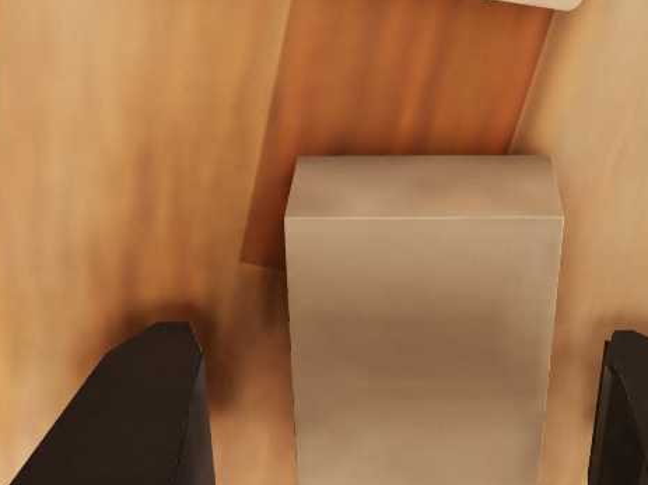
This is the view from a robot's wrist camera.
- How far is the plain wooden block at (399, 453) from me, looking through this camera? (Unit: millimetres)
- 124 mm
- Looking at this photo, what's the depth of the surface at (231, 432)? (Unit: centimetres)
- 14.5 cm
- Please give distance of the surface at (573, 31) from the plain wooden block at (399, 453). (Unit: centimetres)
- 5.2 cm
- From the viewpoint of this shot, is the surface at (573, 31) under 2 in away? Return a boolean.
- false
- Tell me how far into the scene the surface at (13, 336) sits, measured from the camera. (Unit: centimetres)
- 13.8 cm
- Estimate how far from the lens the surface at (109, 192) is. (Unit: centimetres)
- 12.7 cm
